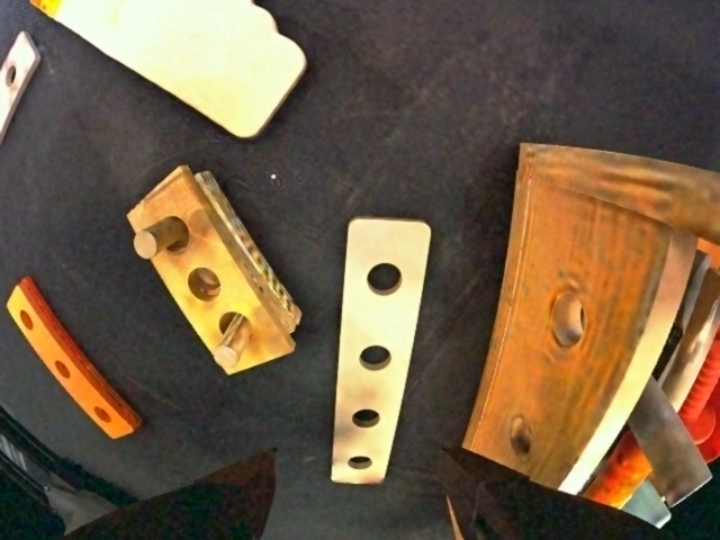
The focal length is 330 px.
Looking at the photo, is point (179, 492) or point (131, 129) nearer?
point (179, 492)

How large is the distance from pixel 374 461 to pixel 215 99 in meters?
0.181

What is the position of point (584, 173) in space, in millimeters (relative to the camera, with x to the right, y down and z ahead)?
(59, -25, 72)

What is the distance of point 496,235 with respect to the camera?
12.2cm

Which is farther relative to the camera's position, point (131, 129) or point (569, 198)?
point (131, 129)

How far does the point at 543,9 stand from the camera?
0.088 metres

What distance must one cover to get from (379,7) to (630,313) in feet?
0.392

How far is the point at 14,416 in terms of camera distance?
0.173m

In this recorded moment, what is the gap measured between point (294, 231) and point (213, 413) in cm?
10.9

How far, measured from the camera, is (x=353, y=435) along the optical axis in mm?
151

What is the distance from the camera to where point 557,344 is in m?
0.088

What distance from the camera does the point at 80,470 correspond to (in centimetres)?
19.2

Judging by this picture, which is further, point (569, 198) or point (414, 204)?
point (414, 204)

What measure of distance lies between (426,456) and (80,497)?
28.2 centimetres

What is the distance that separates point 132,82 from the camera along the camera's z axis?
9.6 centimetres

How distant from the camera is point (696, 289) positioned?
0.230 ft

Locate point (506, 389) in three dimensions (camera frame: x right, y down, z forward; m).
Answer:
(0.058, 0.048, 0.119)

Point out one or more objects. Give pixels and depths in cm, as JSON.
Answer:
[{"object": "orange flat strip", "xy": [132, 413], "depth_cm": 15.2}, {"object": "wooden block", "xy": [203, 316], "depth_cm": 10.8}, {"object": "flat wooden strip", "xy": [370, 315], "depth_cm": 12.6}]
